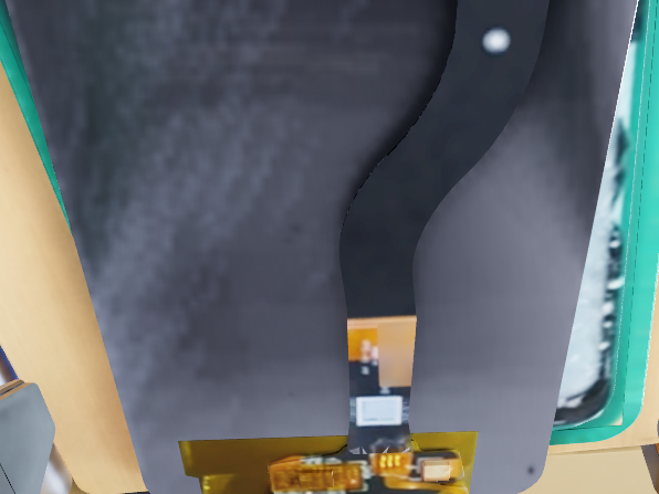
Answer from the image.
Give me the range from the camera to the surface at (x=116, y=60). Answer in a sentence.
=> The surface at (x=116, y=60) lies at roughly 4.3 inches from the camera.
Give me the range from the camera to the surface at (x=10, y=74). Answer in a sentence.
=> The surface at (x=10, y=74) lies at roughly 4.5 inches from the camera.
Give me the range from the camera to the surface at (x=437, y=421). Answer in a sentence.
=> The surface at (x=437, y=421) lies at roughly 6.1 inches from the camera.
Give me the range from the camera to the surface at (x=439, y=440). Answer in a sentence.
=> The surface at (x=439, y=440) lies at roughly 6.2 inches from the camera.
Give me the range from the camera to the surface at (x=399, y=392). Answer in a sentence.
=> The surface at (x=399, y=392) lies at roughly 5.8 inches from the camera.
Give me the range from the camera to the surface at (x=216, y=414). Answer in a sentence.
=> The surface at (x=216, y=414) lies at roughly 6.0 inches from the camera.
How far is the surface at (x=223, y=444) from where the picture was taken? Answer in a sentence.
=> The depth of the surface at (x=223, y=444) is 6.2 inches.
